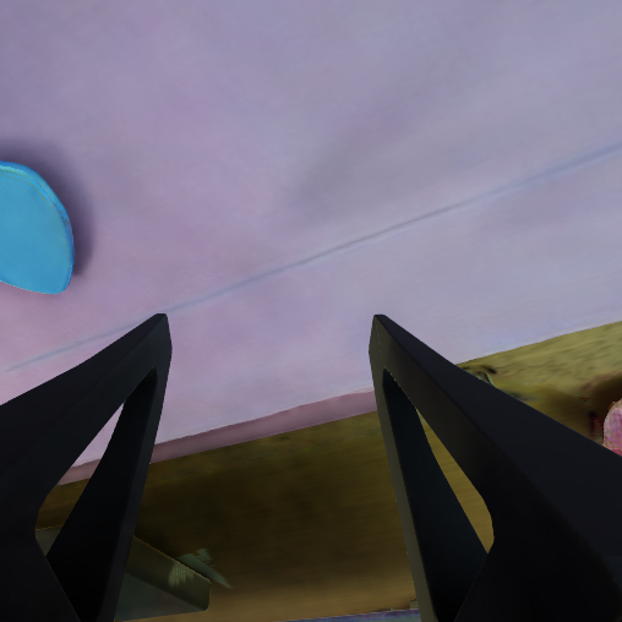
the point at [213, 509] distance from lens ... 281 millimeters.
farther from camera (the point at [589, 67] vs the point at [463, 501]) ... The point at [463, 501].
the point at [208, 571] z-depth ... 363 millimeters.
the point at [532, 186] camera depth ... 121 millimeters.
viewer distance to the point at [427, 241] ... 132 millimeters.
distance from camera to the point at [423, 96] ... 98 millimeters.
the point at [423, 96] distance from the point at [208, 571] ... 386 millimeters.
